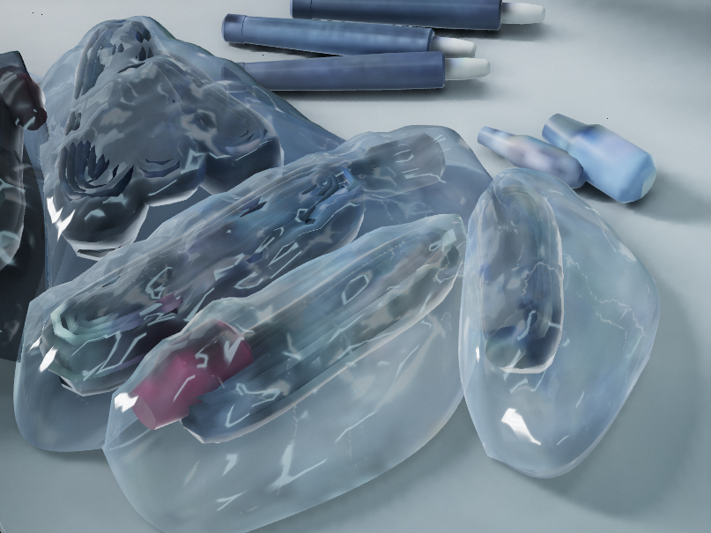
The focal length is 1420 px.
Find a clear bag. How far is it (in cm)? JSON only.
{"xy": [345, 390], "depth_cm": 50.9}
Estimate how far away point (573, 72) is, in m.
0.67
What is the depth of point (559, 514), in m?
0.49
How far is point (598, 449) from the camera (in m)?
0.51
